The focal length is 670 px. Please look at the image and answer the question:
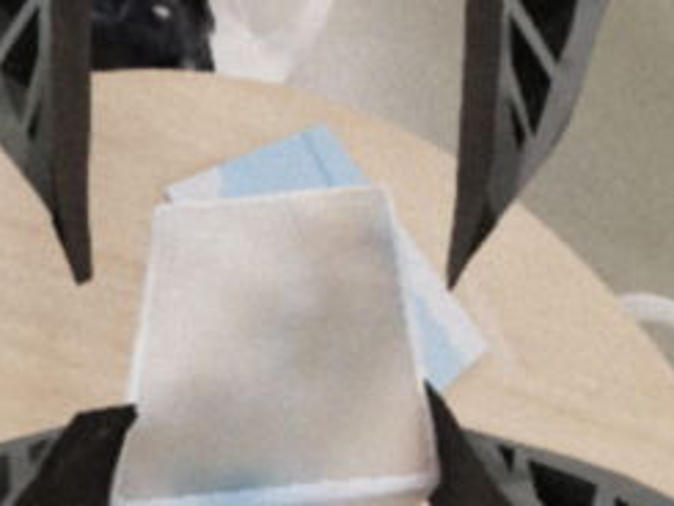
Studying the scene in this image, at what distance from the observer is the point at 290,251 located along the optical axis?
0.13m

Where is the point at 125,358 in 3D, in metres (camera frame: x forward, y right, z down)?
(0.445, -0.145, 0.072)

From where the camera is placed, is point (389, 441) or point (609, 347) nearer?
point (389, 441)

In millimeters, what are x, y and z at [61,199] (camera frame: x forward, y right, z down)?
(126, -54, -10)

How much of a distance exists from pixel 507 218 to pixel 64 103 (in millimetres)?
671

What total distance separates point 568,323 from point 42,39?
674 mm

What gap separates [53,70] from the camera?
124 millimetres

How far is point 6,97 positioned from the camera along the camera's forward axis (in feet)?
0.41

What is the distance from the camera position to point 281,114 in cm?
65.0

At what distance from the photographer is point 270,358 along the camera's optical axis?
117 millimetres

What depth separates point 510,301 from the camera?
2.262 feet

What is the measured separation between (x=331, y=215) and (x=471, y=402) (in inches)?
19.38

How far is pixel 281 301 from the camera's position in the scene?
0.12 metres

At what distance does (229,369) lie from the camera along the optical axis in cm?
11.6

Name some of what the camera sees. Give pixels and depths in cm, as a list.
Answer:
- small grey box (303, 427): 10.8 cm

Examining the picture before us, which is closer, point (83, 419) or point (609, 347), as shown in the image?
point (83, 419)

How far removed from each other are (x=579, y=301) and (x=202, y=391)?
27.41 inches
